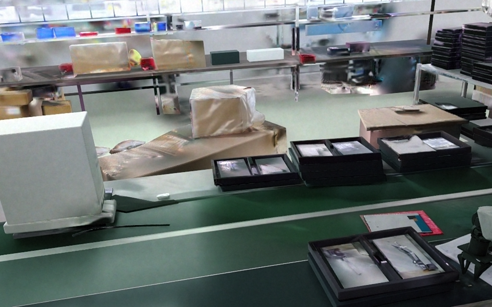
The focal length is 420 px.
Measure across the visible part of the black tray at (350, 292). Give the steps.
Actual size ≈ 43.5 cm
Edges: (321, 271), (439, 253)
Apparent size = √((439 − 321)² + (271 − 253)²) = 119 px
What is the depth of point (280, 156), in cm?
246.6
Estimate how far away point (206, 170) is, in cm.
246.5
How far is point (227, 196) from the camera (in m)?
2.148
